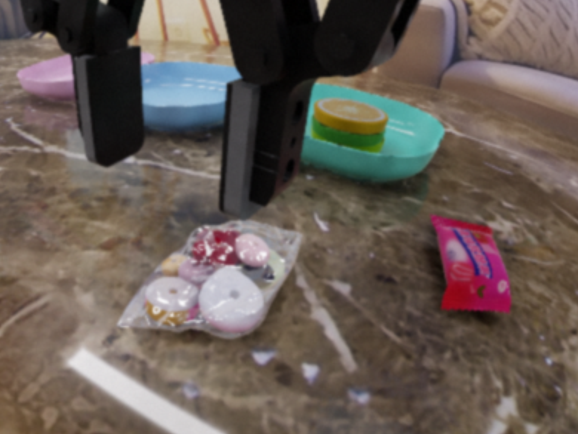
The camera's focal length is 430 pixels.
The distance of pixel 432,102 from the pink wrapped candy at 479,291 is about 333 millimetres.
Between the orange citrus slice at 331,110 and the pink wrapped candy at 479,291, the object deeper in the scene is the orange citrus slice.
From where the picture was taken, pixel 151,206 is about 206 millimetres away.
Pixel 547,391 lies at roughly 134 millimetres from the camera.
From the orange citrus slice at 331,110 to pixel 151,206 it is 133 millimetres.
